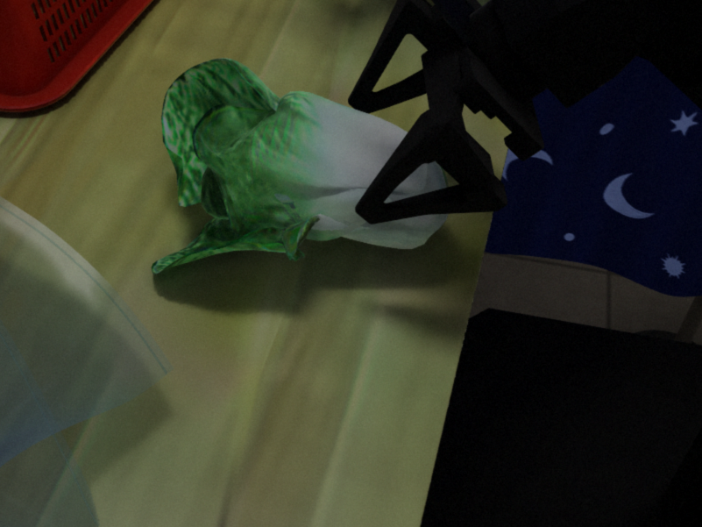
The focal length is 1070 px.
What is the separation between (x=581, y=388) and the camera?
1.232 metres

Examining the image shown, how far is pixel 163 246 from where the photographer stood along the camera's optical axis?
2.168ft

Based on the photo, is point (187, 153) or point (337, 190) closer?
point (337, 190)

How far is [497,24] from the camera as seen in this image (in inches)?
22.20

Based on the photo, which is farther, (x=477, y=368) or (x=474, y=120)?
(x=477, y=368)

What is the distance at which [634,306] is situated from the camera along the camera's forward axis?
65.17 inches

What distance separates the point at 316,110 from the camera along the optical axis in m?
0.625

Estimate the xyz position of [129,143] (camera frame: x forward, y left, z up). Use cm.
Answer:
(72.1, 14.9, 8.0)

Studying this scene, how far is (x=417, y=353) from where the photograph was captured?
62.0cm

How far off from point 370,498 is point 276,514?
0.049m

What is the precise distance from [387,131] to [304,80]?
0.518 ft

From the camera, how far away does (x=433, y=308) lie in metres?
0.644

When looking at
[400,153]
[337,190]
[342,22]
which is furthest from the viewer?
[342,22]

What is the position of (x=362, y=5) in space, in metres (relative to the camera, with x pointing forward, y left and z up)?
(0.847, -0.009, 0.201)

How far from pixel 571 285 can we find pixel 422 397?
3.670 feet

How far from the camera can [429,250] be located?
676 mm

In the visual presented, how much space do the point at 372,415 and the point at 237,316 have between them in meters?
0.103
